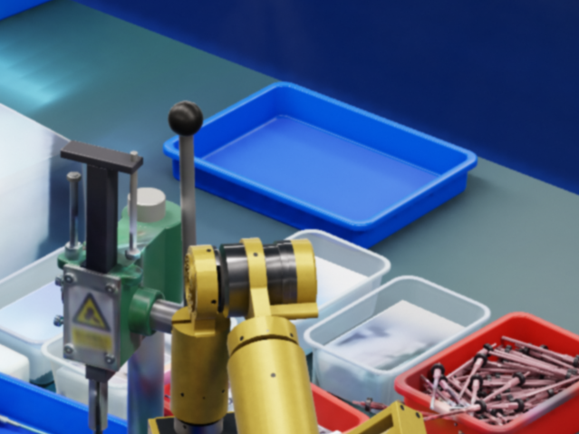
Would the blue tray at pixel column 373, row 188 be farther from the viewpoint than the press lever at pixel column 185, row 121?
Yes
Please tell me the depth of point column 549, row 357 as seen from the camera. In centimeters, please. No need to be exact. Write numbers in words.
Four hundred nine centimetres
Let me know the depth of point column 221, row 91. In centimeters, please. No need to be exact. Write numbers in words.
Four hundred seventy-one centimetres
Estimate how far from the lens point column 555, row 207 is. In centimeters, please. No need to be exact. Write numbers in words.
Four hundred forty-seven centimetres
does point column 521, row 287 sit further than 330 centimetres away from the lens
Yes
